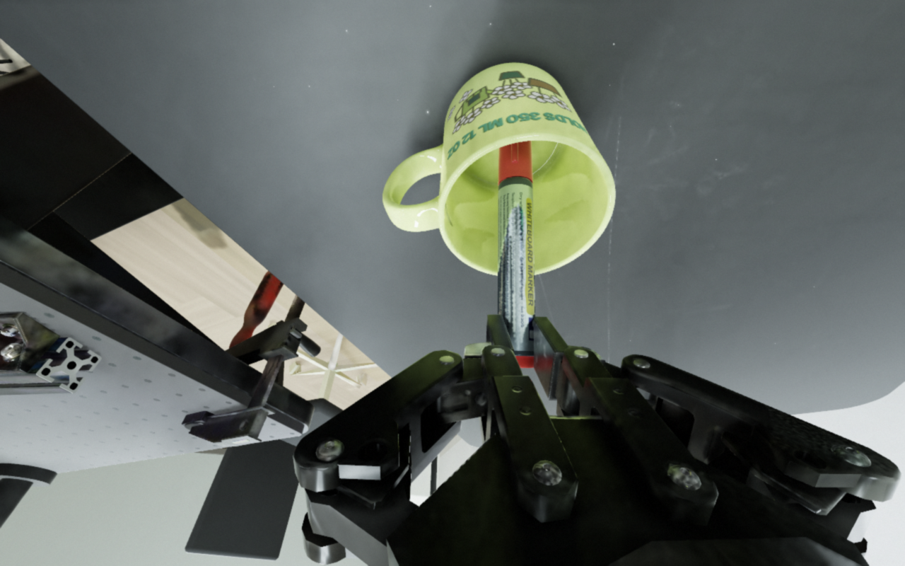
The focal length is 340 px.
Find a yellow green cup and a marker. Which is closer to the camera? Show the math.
Yellow green cup: pixel (569, 204), depth ≈ 20.8 cm
Marker: pixel (513, 188), depth ≈ 17.0 cm
Depths: 17.0 < 20.8
Closer to the camera: marker
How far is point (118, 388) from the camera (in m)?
0.313
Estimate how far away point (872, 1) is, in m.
0.181
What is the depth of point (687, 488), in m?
0.062
